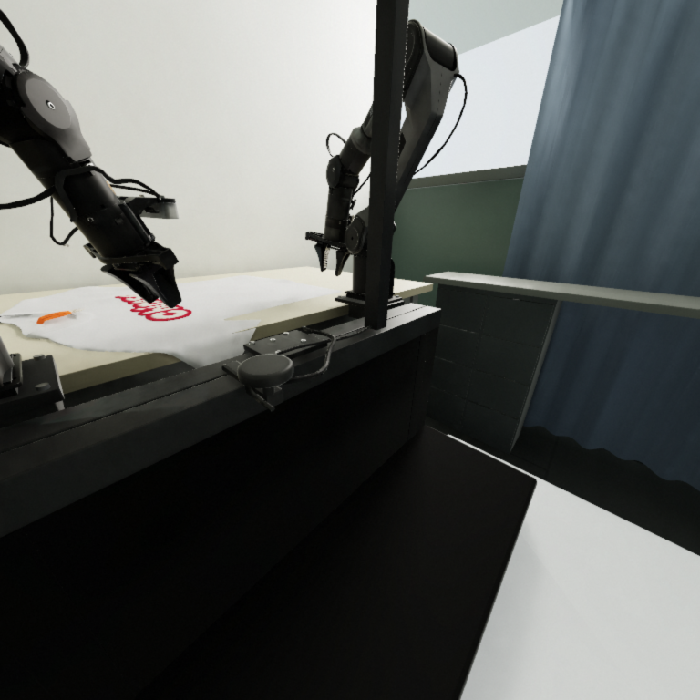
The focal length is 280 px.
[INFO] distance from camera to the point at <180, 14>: 32.4 inches
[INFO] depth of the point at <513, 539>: 19.2 inches
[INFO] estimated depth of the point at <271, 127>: 43.3 inches
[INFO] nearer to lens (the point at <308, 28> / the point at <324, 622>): the point at <324, 622>
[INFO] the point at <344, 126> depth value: 53.3 inches
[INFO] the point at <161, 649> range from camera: 12.8 inches
